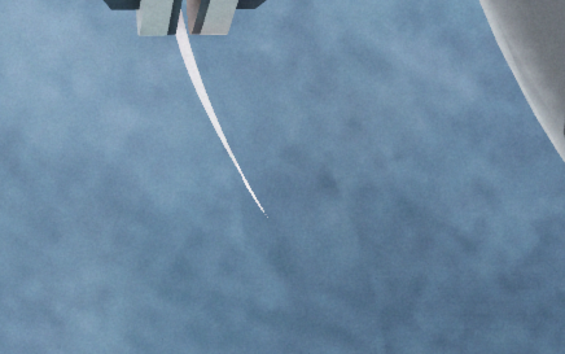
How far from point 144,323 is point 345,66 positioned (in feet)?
0.22

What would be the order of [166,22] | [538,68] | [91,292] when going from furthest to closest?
[91,292]
[166,22]
[538,68]

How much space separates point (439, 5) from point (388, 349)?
0.07 m

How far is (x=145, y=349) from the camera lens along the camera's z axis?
24.69 inches

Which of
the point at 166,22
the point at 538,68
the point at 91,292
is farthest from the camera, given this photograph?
the point at 91,292

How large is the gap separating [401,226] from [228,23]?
0.07 meters

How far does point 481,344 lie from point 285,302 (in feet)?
0.13

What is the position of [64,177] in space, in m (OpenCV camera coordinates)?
(-0.043, 0.000, 0.638)

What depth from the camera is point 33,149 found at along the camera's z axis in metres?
0.64

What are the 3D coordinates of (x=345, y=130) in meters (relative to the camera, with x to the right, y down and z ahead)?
(0.012, -0.009, 0.649)

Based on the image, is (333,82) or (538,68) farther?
(333,82)

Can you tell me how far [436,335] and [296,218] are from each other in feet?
0.12

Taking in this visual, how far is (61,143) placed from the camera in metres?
0.64

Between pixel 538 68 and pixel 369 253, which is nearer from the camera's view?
pixel 538 68

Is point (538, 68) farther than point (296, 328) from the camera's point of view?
No

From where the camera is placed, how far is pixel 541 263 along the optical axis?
644mm

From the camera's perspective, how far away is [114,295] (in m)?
0.63

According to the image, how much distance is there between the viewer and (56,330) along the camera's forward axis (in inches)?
24.66

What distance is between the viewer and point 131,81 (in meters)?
0.65

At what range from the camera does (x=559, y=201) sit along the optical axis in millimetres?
649

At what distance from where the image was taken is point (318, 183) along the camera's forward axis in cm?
64.4

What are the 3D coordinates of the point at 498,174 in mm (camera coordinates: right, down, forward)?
(43, -1, 649)
